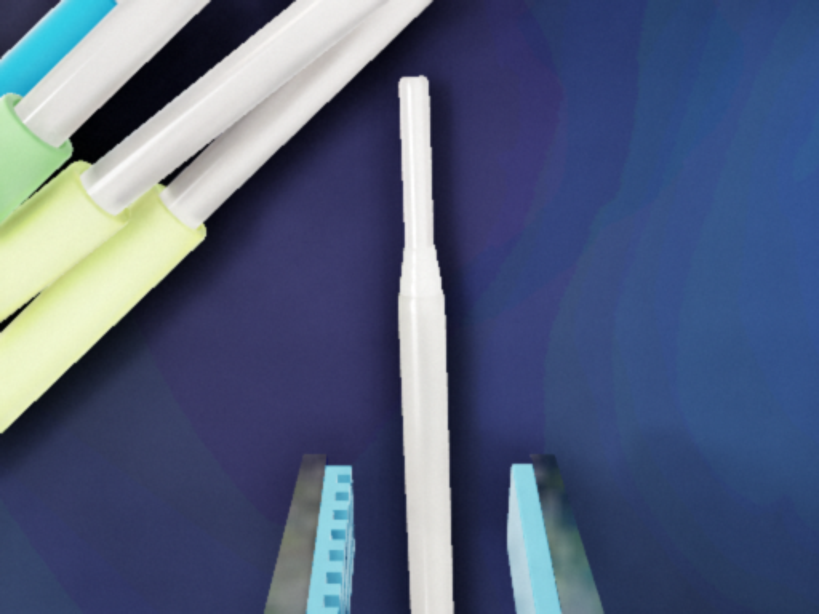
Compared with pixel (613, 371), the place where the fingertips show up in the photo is lower.
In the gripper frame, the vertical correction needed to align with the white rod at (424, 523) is 17 mm down.
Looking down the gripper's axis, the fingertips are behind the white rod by 15 mm.
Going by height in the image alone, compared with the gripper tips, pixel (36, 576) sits lower.
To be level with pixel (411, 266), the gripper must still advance 26 mm.
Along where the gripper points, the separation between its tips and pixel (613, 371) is 28 mm.
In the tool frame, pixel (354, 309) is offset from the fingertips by 13 mm left, 18 mm up and 31 mm forward.
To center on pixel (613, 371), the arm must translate right.
